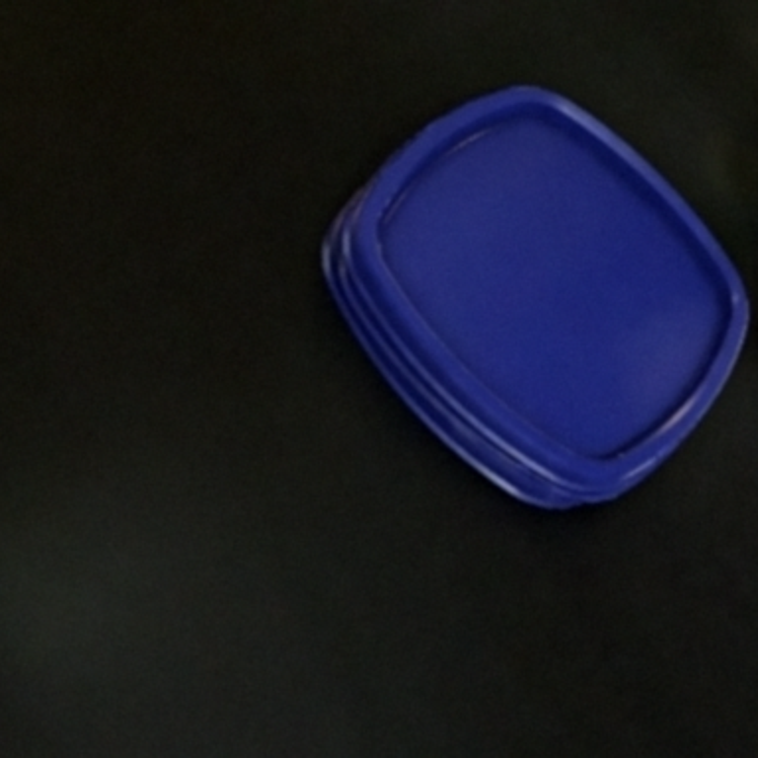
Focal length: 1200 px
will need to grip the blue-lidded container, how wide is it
I'd say 17.2 cm.

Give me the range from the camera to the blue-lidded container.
That's 50.8 cm.

